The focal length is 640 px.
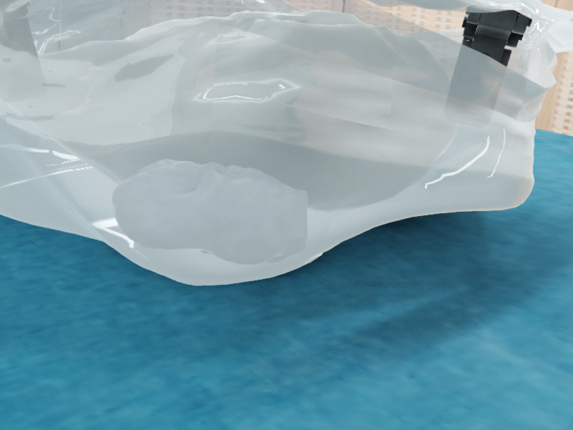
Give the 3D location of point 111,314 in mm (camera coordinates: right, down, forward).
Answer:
(-66, 38, 246)

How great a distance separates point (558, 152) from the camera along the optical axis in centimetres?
56.8

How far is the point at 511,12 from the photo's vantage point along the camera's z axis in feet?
0.865

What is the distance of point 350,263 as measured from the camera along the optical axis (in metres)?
0.305

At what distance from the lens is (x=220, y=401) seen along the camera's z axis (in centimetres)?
19.8

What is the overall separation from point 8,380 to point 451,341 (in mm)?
153

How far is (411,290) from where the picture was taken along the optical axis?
0.281 meters

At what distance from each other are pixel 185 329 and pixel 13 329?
60 millimetres

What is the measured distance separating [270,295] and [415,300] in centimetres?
6.1

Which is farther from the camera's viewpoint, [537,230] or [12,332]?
[537,230]

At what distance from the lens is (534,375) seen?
22.1 centimetres

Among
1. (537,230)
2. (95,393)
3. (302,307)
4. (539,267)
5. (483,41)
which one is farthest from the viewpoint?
(537,230)

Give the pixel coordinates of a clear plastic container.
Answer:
(162, 128)

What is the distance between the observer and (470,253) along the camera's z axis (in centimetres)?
32.5

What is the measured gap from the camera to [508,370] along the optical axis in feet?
0.732

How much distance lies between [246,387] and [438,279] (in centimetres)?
12.3

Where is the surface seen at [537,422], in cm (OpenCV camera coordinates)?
(7.7, 6.3, 19.6)

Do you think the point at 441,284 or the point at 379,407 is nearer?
the point at 379,407
